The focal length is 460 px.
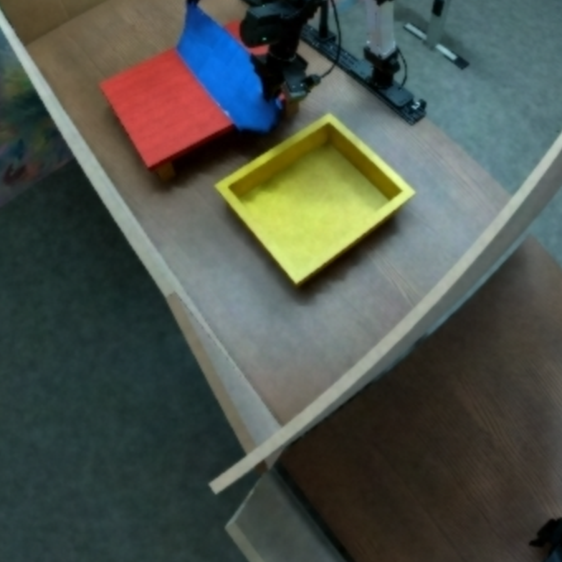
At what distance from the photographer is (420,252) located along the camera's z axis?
1.035m

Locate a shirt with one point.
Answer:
(225, 57)

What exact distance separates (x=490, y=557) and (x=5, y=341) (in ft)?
6.148

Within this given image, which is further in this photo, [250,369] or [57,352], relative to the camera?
[57,352]

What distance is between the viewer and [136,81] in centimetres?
110.8

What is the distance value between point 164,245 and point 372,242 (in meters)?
0.486

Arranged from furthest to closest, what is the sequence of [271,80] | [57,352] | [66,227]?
[66,227]
[57,352]
[271,80]

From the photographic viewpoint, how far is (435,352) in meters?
0.950

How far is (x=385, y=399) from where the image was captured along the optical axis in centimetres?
91.6

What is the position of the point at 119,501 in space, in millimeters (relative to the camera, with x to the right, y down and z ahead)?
(-551, 828, 1478)

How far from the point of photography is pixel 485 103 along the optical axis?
7.045 ft

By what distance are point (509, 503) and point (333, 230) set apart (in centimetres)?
73.7

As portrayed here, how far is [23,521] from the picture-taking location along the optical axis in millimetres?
1419

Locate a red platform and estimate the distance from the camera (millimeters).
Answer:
(162, 126), 1045 millimeters

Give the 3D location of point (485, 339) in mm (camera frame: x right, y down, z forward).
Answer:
(459, 138, 957)

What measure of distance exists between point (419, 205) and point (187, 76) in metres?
0.685

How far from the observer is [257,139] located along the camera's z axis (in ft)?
3.791

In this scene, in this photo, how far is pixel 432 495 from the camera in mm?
841

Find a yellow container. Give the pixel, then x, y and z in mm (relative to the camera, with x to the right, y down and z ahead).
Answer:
(319,207), at (94, -172, 1074)

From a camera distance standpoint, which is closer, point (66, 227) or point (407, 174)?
point (407, 174)
